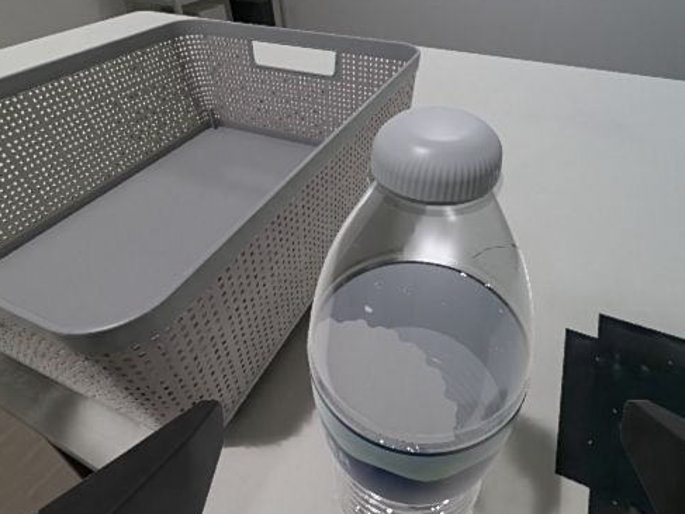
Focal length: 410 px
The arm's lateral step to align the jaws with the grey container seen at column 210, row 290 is 8.1 cm left.
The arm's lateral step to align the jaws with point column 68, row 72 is 28.1 cm left.
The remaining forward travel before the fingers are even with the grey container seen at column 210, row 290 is 8.9 cm.
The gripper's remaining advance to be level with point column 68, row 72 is 31.2 cm.
